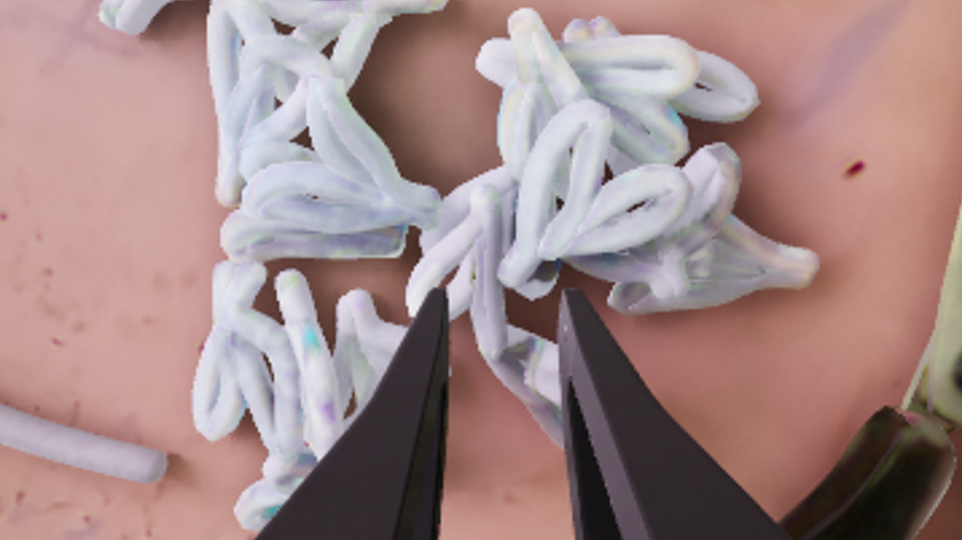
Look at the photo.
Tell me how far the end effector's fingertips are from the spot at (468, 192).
roughly 2.8 centimeters
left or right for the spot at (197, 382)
I'd say left.
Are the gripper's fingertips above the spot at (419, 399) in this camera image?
Yes.
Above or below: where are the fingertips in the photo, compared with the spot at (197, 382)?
In the photo, the fingertips are above the spot at (197, 382).
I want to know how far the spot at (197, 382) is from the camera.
It's about 14.2 centimeters away.
